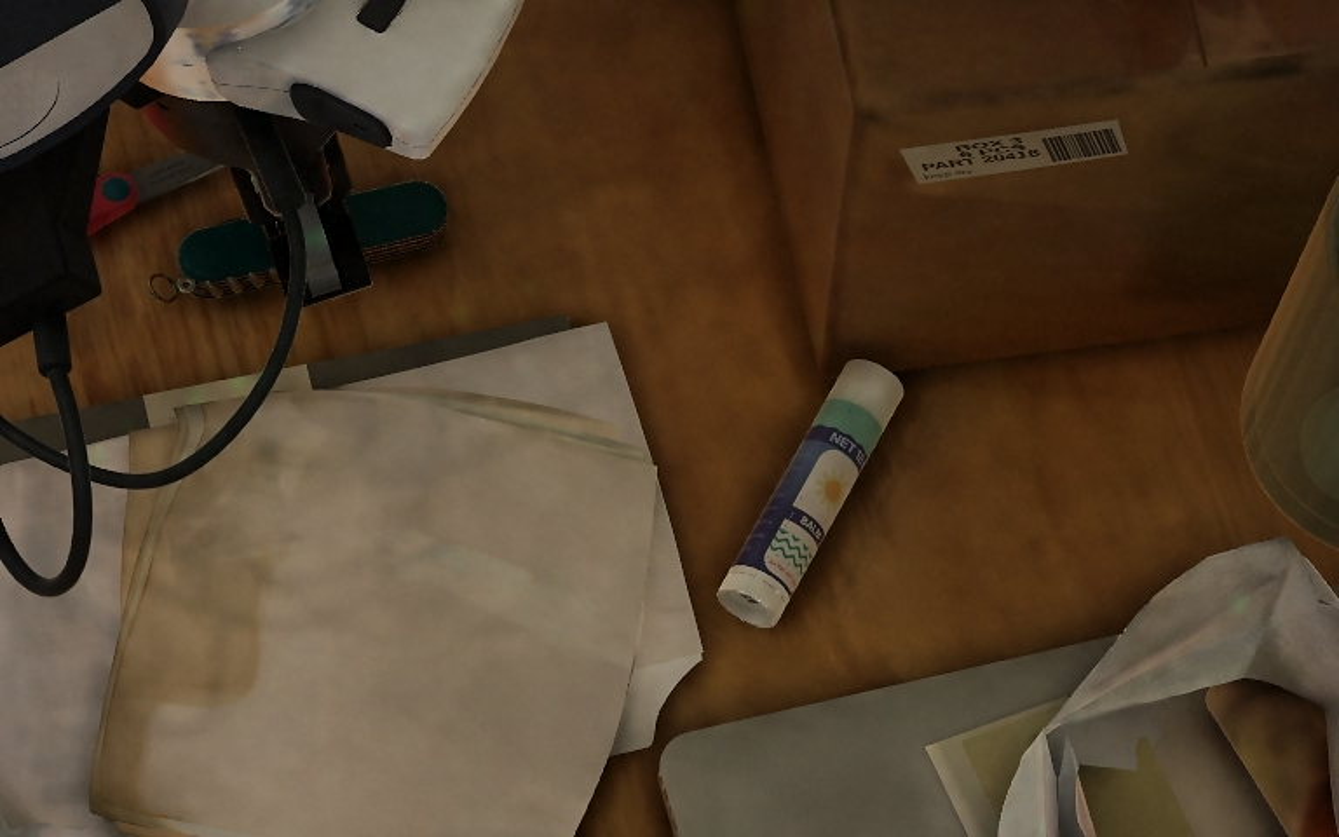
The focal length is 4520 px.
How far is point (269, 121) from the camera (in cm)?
131.7
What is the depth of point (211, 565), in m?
1.431
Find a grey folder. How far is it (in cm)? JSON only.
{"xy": [403, 358], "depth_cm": 147.4}
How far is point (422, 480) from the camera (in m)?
1.452
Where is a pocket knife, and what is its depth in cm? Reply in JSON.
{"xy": [218, 272], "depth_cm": 147.1}
